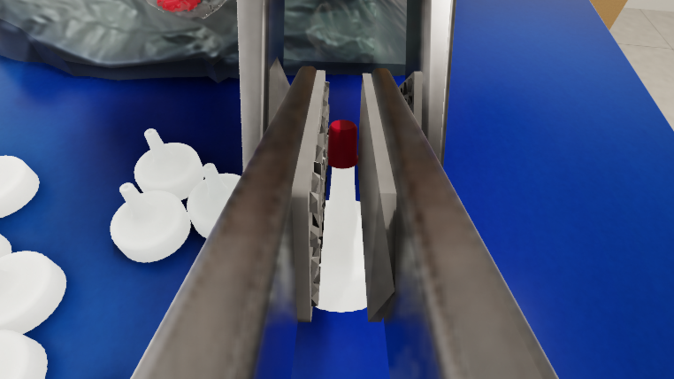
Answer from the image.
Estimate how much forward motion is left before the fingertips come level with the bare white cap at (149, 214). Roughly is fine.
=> Roughly 5 centimeters.
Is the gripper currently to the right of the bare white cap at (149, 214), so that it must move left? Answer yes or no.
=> Yes.
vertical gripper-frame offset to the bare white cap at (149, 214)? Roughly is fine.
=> 7 centimeters down.
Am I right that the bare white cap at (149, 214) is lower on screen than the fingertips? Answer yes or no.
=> Yes.
